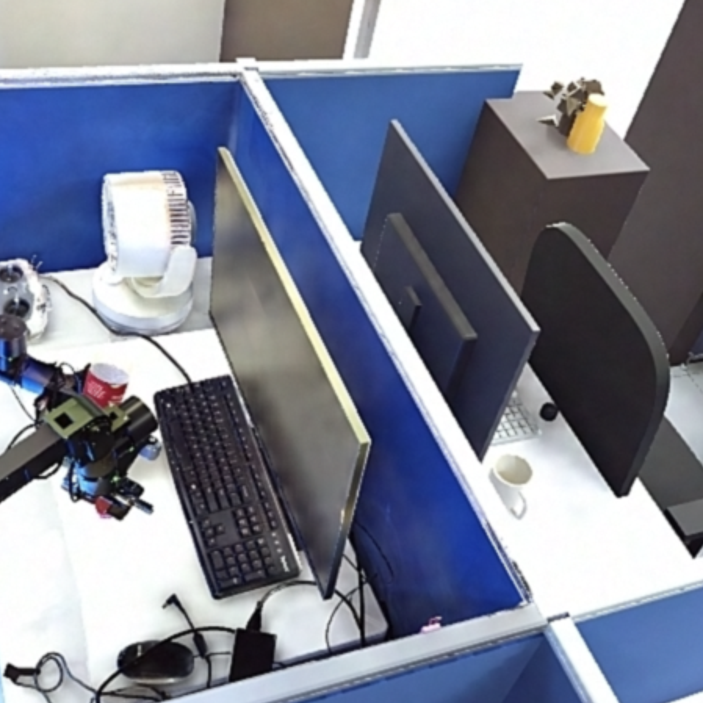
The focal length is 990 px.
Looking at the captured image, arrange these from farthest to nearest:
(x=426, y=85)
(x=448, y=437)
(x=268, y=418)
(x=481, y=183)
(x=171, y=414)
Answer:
(x=481, y=183) > (x=426, y=85) > (x=171, y=414) > (x=268, y=418) > (x=448, y=437)

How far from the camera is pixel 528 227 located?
2.091m

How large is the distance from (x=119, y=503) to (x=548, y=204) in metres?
1.122

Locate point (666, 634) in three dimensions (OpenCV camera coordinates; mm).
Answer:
(434, 391, 1347)

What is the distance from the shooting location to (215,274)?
5.604 ft

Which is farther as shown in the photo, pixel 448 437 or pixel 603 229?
pixel 603 229

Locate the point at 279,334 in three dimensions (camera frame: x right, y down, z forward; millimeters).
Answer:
(-103, -24, 1407)

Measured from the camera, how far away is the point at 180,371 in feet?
6.090

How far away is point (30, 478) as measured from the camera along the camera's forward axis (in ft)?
4.008

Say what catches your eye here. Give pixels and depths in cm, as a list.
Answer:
- black computer monitor (313, 467): 135.7 cm
- black keyboard (216, 520): 161.9 cm
- white fan (140, 292): 198.0 cm
- black computer mouse (155, 672): 140.8 cm

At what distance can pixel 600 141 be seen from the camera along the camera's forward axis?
214.5 cm

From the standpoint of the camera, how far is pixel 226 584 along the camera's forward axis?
1536 mm

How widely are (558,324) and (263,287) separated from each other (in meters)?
0.764

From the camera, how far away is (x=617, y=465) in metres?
1.887

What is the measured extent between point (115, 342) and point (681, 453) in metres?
1.374

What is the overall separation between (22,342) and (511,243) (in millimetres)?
1073

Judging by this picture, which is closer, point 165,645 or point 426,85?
point 165,645

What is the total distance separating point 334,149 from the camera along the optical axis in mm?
2128
